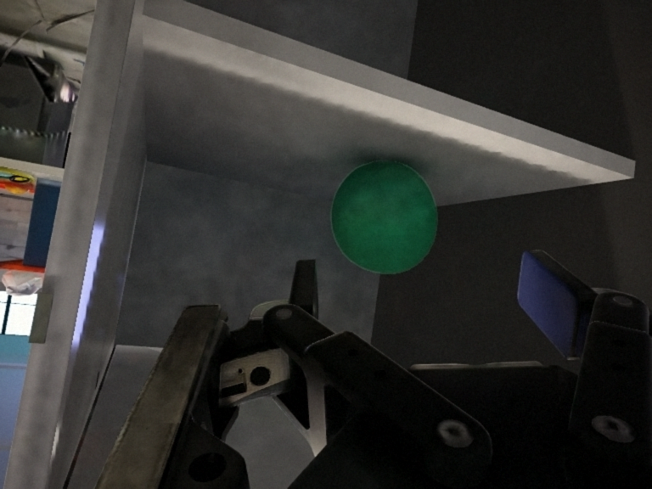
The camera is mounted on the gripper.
What is the depth value of the orange-red tray located at (12, 264)? Use cm. Roughly is fine. Don't use digits.
One hundred thirty centimetres.
What is the depth value of the surface at (340, 370)? Use cm. Roughly is fine. Don't use digits.
Nine centimetres.
What is the depth value of the surface at (613, 477)? Use cm. Roughly is fine. Don't use digits.
Seven centimetres.
What is the depth value of the surface at (190, 314)? Use cm. Roughly is fine. Don't use digits.
Eleven centimetres.
What is the depth value of the surface at (508, 400)? Use cm. Roughly is fine. Don't use digits.
Nine centimetres.
